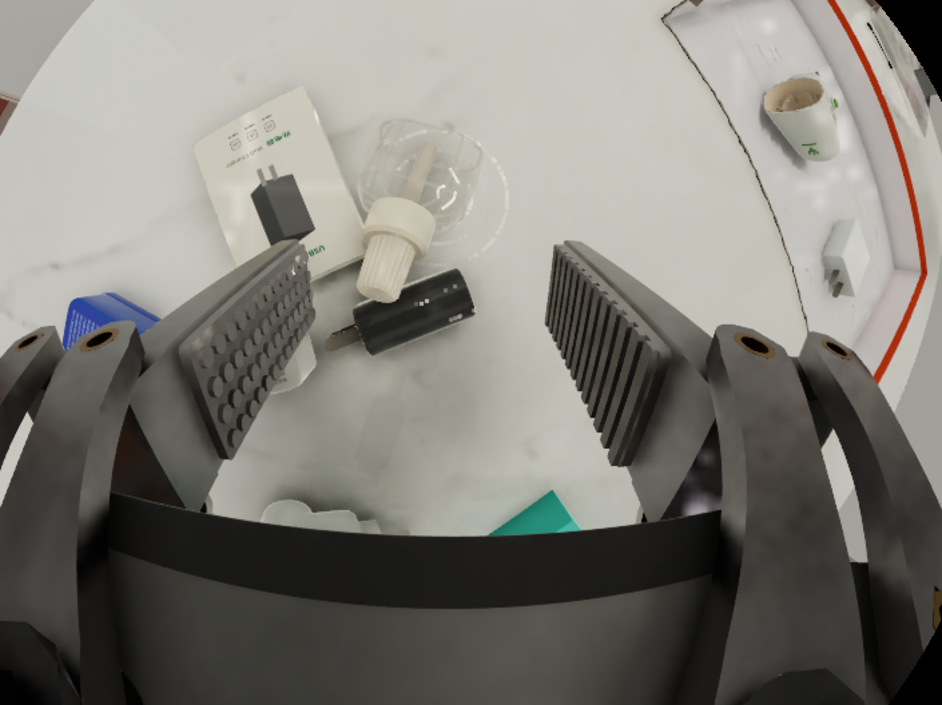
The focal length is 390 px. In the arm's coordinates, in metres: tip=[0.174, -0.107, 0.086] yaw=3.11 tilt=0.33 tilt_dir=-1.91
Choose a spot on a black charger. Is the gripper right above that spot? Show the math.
Black charger: pixel (425, 297)
Going straight down, the gripper lands at: (417, 273)
Offset right in the image: about 0.001 m
Offset up in the image: about -0.008 m
Image right, in the arm's axes = (cos(yaw), sin(yaw)) = (cos(3.11), sin(3.11)) = (-1.000, 0.032)
Image up, in the arm's axes = (-sin(yaw), cos(yaw)) = (-0.032, -1.000)
Move = offset right * image right + offset up * image up = 0.001 * (-1.000, 0.032) + (-0.008) * (-0.032, -1.000) = (-0.001, 0.008) m
New position = tip + move = (0.174, -0.107) + (-0.001, 0.008) = (0.173, -0.099) m
Distance to move = sqrt((-0.001)^2 + 0.008^2) = 0.008 m
Lined up (within 0.02 m)? 0.008 < 0.02, so yes
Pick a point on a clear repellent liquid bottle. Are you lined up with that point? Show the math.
Clear repellent liquid bottle: pixel (446, 170)
Going straight down, the gripper lands at: (417, 273)
Offset right in the image: about 0.009 m
Offset up in the image: about 0.039 m
Image right, in the arm's axes = (cos(yaw), sin(yaw)) = (cos(3.11), sin(3.11)) = (-1.000, 0.032)
Image up, in the arm's axes = (-sin(yaw), cos(yaw)) = (-0.032, -1.000)
Move = offset right * image right + offset up * image up = 0.009 * (-1.000, 0.032) + 0.039 * (-0.032, -1.000) = (-0.010, -0.039) m
New position = tip + move = (0.174, -0.107) + (-0.010, -0.039) = (0.164, -0.146) m
Distance to move = sqrt((-0.010)^2 + (-0.039)^2) = 0.040 m
Lined up (within 0.02 m)? 0.040 >= 0.02, so no
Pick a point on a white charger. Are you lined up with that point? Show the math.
White charger: pixel (837, 258)
Going straight down, the gripper lands at: (417, 273)
Offset right in the image: about 0.301 m
Offset up in the image: about 0.037 m
Image right, in the arm's axes = (cos(yaw), sin(yaw)) = (cos(3.11), sin(3.11)) = (-1.000, 0.032)
Image up, in the arm's axes = (-sin(yaw), cos(yaw)) = (-0.032, -1.000)
Move = offset right * image right + offset up * image up = 0.301 * (-1.000, 0.032) + 0.037 * (-0.032, -1.000) = (-0.302, -0.027) m
New position = tip + move = (0.174, -0.107) + (-0.302, -0.027) = (-0.128, -0.134) m
Distance to move = sqrt((-0.302)^2 + (-0.027)^2) = 0.303 m
Lined up (within 0.02 m)? 0.303 >= 0.02, so no
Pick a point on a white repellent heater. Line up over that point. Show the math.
White repellent heater: pixel (811, 139)
Going straight down, the gripper lands at: (417, 273)
Offset right in the image: about 0.247 m
Offset up in the image: about 0.109 m
Image right, in the arm's axes = (cos(yaw), sin(yaw)) = (cos(3.11), sin(3.11)) = (-1.000, 0.032)
Image up, in the arm's axes = (-sin(yaw), cos(yaw)) = (-0.032, -1.000)
Move = offset right * image right + offset up * image up = 0.247 * (-1.000, 0.032) + 0.109 * (-0.032, -1.000) = (-0.250, -0.101) m
New position = tip + move = (0.174, -0.107) + (-0.250, -0.101) = (-0.076, -0.208) m
Distance to move = sqrt((-0.250)^2 + (-0.101)^2) = 0.270 m
Lined up to begin with (within 0.02 m)? 0.270 >= 0.02, so no
